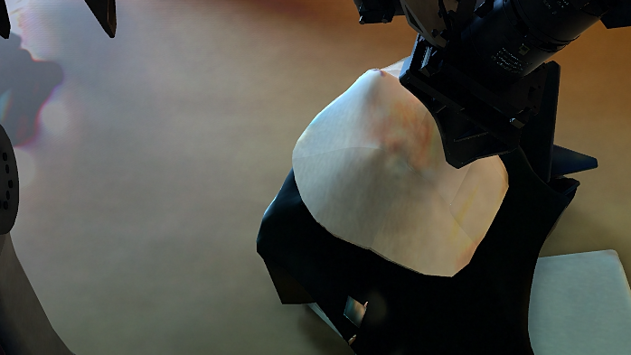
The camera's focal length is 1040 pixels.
**Where along the depth axis is the spot at (x=381, y=326), counting from the camera (centimeters)?**
84.0

**Estimate depth: the spot at (x=579, y=145). Give it in centimeters.**
110.3

**how about the spot at (x=514, y=57), is it farther than 40 cm from the camera
Reply YES or NO.**
YES

**Looking at this photo, what's the depth of the spot at (x=188, y=89) (centimeters)?**
126.0

**How far is the spot at (x=451, y=185) from where the picture was taken (centimeters)?**
84.1

**Between the spot at (x=605, y=306) and the spot at (x=319, y=98), which is further from where the shot was taken?**
spot at (x=319, y=98)

**If you measured straight from the spot at (x=514, y=57) to the spot at (x=319, y=98) with a ruler, what would you get (centimeters)?**
53.5

